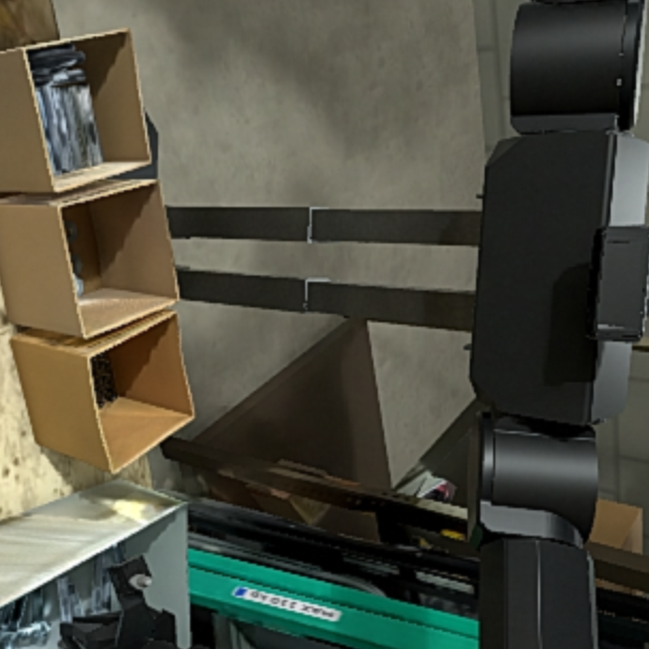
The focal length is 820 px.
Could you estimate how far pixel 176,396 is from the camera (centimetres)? It's 75cm away.
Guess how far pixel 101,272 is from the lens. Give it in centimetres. Depth: 77cm.
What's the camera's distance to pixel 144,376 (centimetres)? Maybe 77cm.
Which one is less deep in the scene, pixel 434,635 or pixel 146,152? Going with pixel 146,152.
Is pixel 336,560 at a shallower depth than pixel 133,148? no
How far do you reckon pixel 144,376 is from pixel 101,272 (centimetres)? Approximately 11cm.
